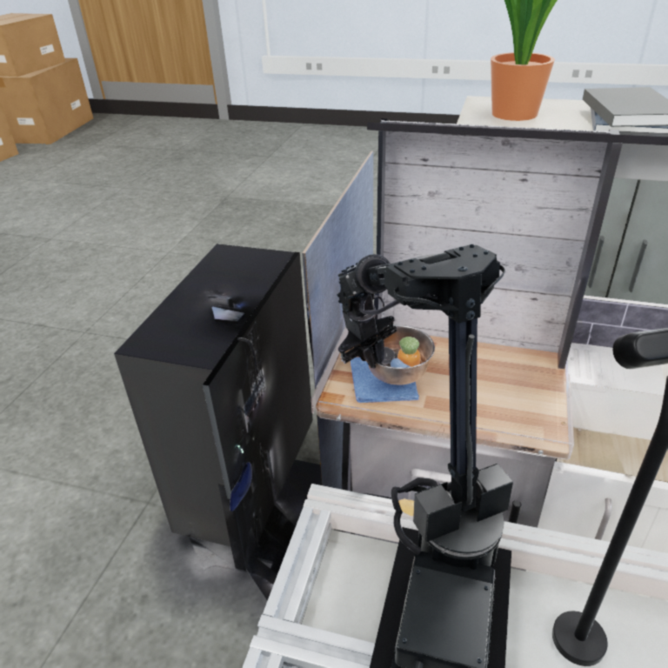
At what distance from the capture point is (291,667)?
2.210 feet

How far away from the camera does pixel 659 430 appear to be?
19.36 inches

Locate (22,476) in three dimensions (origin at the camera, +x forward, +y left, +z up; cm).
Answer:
(155.9, 82.0, -37.4)

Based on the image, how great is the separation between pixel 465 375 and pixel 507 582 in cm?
30.4

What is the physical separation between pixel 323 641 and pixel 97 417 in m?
1.263

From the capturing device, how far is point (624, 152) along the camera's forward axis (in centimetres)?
85.3

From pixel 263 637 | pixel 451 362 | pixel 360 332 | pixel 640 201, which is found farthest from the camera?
pixel 640 201

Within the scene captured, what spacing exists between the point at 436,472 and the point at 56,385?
1.347m

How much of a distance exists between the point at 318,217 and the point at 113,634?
198.7 cm

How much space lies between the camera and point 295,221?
2.747 meters

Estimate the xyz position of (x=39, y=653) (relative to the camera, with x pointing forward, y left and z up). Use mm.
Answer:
(1183, 588, -638)

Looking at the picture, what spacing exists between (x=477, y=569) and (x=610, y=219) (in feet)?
3.579

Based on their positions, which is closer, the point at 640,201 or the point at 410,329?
the point at 410,329

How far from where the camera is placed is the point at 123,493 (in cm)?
150.0

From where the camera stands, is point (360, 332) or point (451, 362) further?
point (360, 332)

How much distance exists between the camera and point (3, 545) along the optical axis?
1388 mm

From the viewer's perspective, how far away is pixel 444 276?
1.729 feet

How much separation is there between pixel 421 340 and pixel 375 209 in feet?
6.329

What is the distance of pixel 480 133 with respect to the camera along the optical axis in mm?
839

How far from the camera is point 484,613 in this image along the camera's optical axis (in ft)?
2.023

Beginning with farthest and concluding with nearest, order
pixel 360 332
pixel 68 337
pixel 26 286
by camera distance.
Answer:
pixel 26 286 → pixel 68 337 → pixel 360 332

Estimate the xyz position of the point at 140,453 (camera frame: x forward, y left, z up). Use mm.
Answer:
(1608, 525, -325)
